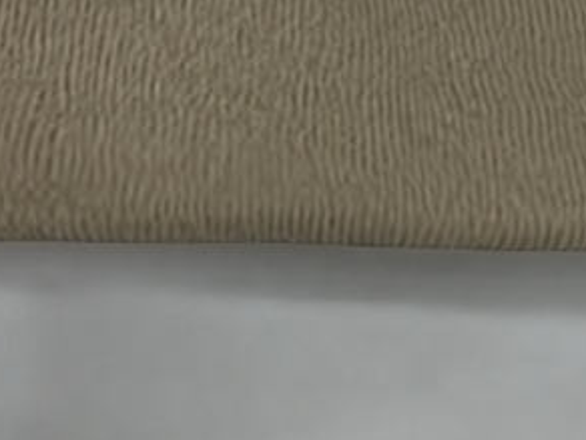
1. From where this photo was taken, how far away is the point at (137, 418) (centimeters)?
21.2
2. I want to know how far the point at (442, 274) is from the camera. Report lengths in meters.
0.223
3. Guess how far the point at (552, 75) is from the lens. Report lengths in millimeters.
224
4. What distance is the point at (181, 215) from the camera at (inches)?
8.2
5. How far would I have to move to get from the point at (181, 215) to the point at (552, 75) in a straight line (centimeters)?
8.4
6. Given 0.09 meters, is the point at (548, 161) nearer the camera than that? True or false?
False.
